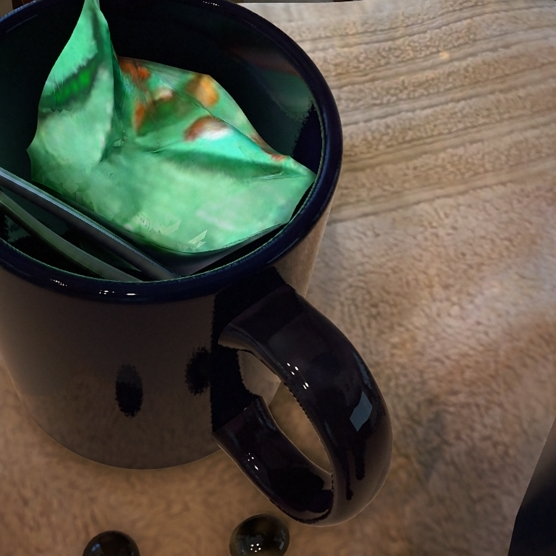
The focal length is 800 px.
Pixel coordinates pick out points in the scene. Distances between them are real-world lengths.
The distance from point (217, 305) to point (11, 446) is 10.2 centimeters.
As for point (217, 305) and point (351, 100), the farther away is point (351, 100).
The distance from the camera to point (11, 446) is 21.7 centimeters.
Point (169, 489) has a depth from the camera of 21.7 centimeters.
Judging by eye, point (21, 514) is 20.7 centimeters from the camera.
